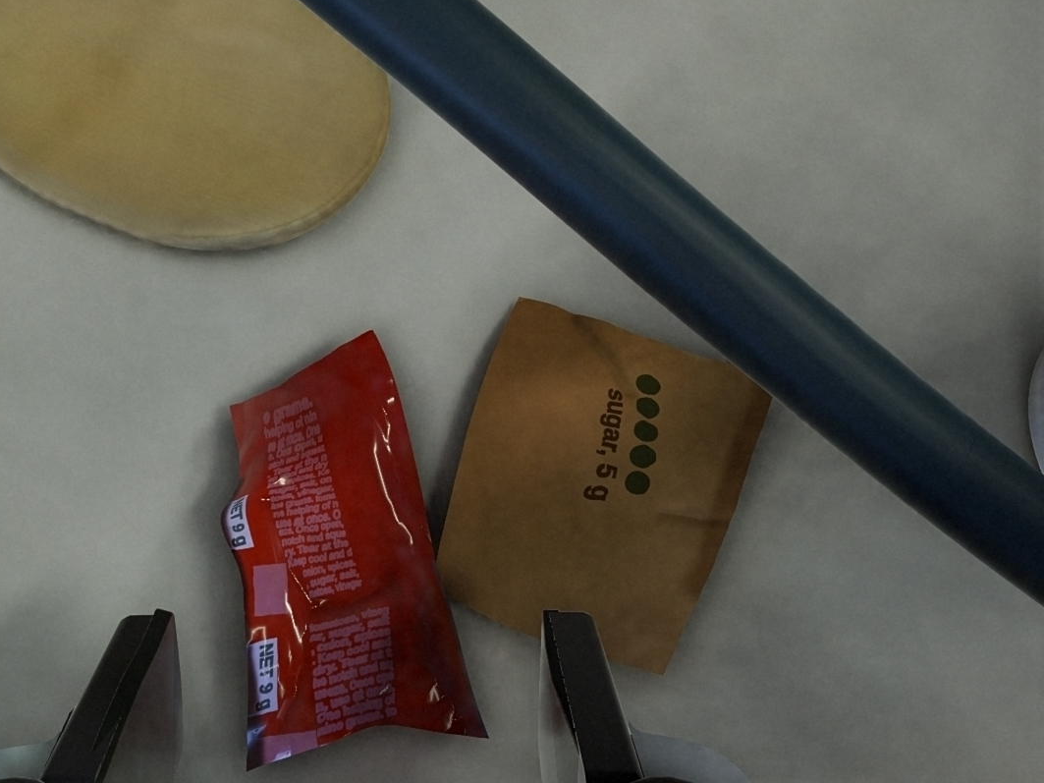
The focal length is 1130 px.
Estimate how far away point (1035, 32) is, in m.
0.228
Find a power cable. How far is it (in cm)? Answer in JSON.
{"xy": [521, 128], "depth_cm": 8.6}
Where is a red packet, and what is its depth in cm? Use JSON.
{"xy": [327, 607], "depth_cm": 17.5}
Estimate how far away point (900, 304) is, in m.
0.206
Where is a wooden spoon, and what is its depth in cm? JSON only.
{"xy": [245, 128], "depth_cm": 21.7}
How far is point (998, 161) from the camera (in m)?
0.217
